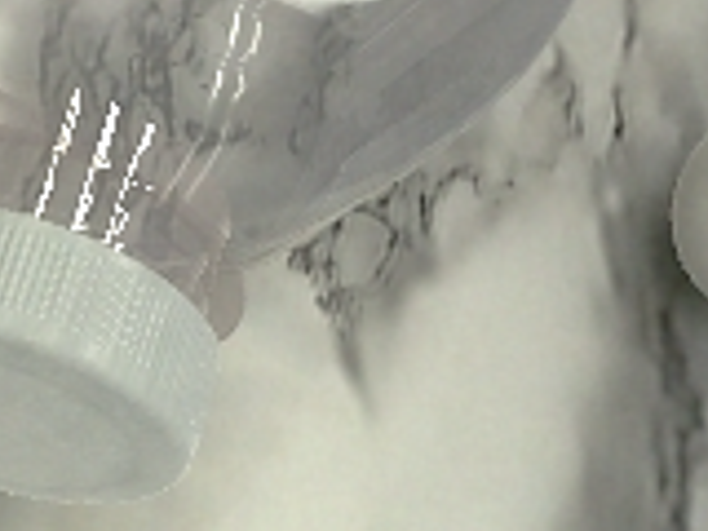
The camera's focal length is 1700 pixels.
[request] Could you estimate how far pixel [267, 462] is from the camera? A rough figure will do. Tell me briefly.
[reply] The camera depth at pixel [267, 462] is 8 inches.
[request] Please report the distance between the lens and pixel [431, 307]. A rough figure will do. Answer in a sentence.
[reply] In this image, the depth of pixel [431, 307] is roughly 9 inches.
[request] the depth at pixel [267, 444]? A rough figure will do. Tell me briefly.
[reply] The depth of pixel [267, 444] is 8 inches.
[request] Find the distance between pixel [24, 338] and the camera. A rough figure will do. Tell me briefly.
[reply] The distance between the lens and pixel [24, 338] is 5 inches.
